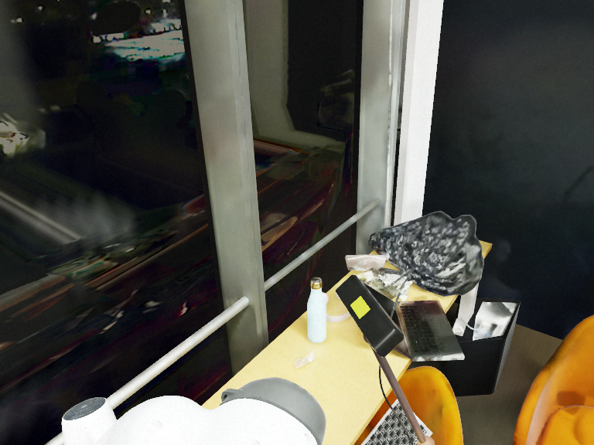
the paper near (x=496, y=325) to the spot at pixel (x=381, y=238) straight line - 0.72 m
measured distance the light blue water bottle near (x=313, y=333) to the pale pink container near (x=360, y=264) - 0.52 m
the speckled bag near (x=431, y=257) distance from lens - 1.97 m
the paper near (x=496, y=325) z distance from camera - 2.30 m
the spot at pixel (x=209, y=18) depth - 1.29 m
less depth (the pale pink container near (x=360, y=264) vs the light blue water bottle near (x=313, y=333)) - The light blue water bottle
